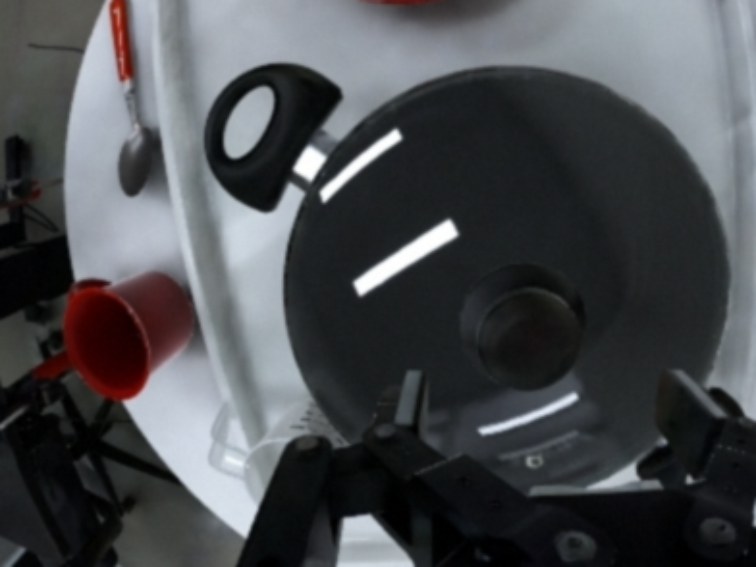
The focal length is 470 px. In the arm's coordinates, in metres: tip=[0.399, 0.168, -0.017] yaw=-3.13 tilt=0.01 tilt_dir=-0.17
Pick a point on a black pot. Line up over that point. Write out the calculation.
Black pot: pixel (297, 145)
Where the gripper would land: (531, 353)
Gap right in the picture ≈ -0.112 m
Gap up in the picture ≈ 0.090 m
Picture right, in the arm's axes = (cos(yaw), sin(yaw)) = (cos(-3.13), sin(-3.13)) = (-1.000, -0.012)
Picture up, in the arm's axes = (-sin(yaw), cos(yaw)) = (0.012, -1.000)
Move = gap right × picture right + gap up × picture up = -0.112 × (-1.000, -0.012) + 0.090 × (0.012, -1.000) = (0.113, -0.089) m
Goal = tip + move = (0.399, 0.168) + (0.113, -0.089) = (0.512, 0.079) m
Distance to move = √(0.113² + (-0.089)²) = 0.144 m
Lined up already (within 0.02 m)? 0.144 ≥ 0.02, so no
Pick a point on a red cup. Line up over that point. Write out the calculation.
Red cup: pixel (143, 309)
Where the gripper would land: (531, 353)
Gap right in the picture ≈ -0.260 m
Gap up in the picture ≈ -0.009 m (as if seen from straight overhead; perspective puts the point's pixel above the landing spot)
Picture right, in the arm's axes = (cos(yaw), sin(yaw)) = (cos(-3.13), sin(-3.13)) = (-1.000, -0.012)
Picture up, in the arm's axes = (-sin(yaw), cos(yaw)) = (0.012, -1.000)
Move = gap right × picture right + gap up × picture up = -0.260 × (-1.000, -0.012) + (-0.009) × (0.012, -1.000) = (0.260, 0.012) m
Goal = tip + move = (0.399, 0.168) + (0.260, 0.012) = (0.659, 0.180) m
Distance to move = √(0.260² + 0.012²) = 0.260 m
Lined up already (within 0.02 m)? 0.260 ≥ 0.02, so no
